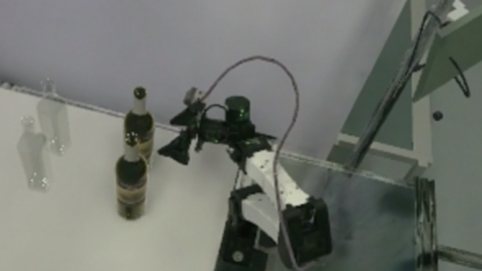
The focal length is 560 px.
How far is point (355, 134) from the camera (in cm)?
168.8
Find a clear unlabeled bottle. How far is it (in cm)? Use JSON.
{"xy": [40, 160], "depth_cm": 127.4}
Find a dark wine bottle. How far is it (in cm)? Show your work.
Location: (136, 196)
Endpoints: (114, 176), (148, 176)
Apparent span = 148 - 114 = 34 px
Actual span ~ 7.4 cm
Distance from the camera = focal length * actual span / apparent span = 560 * 7.4 / 34 = 121.9 cm
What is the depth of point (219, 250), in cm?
137.6
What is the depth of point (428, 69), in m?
1.082
